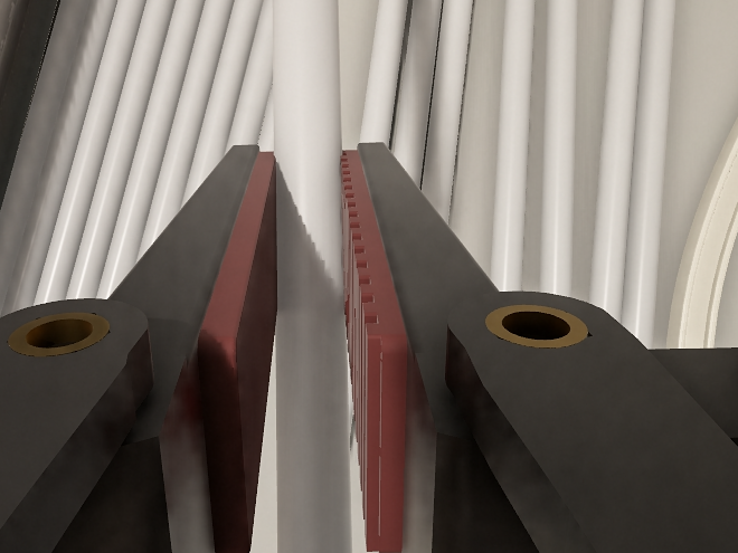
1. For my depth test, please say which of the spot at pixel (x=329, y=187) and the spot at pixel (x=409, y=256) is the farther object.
The spot at pixel (x=329, y=187).
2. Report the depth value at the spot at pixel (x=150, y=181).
10.6 inches.
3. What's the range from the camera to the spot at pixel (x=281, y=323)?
4.3 inches.
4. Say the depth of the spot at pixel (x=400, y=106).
10.9 inches.
